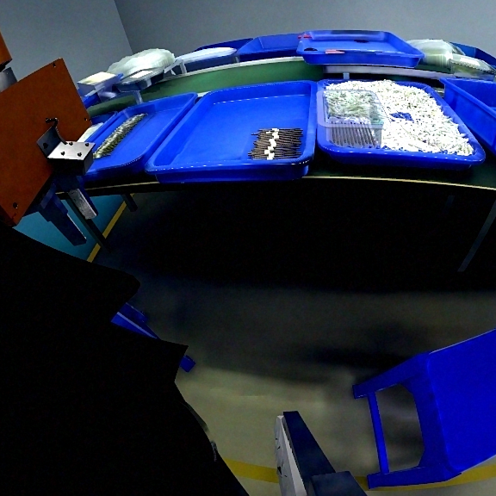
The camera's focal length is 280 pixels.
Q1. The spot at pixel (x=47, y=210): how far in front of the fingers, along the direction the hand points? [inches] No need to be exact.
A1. approx. 5 inches

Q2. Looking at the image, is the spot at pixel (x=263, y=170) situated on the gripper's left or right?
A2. right

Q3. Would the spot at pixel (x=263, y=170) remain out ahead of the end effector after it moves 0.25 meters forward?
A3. yes

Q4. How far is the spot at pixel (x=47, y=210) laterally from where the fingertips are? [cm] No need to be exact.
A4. left: 17 centimeters

